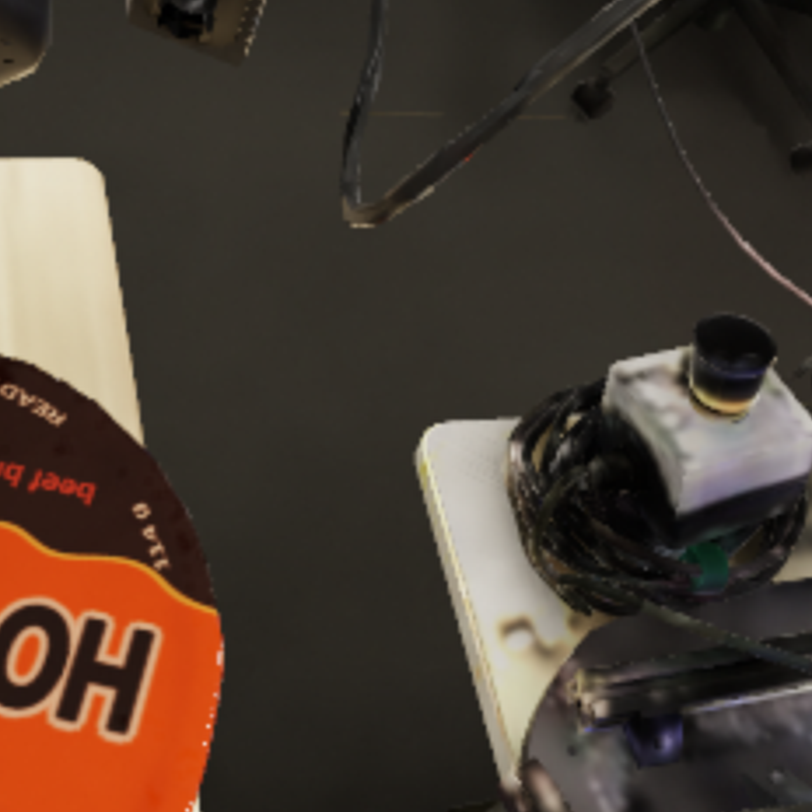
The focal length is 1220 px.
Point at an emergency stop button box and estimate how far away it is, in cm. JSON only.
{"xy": [659, 432], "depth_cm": 58.0}
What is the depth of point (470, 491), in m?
0.646
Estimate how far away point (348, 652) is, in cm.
136.7
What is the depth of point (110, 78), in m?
1.891
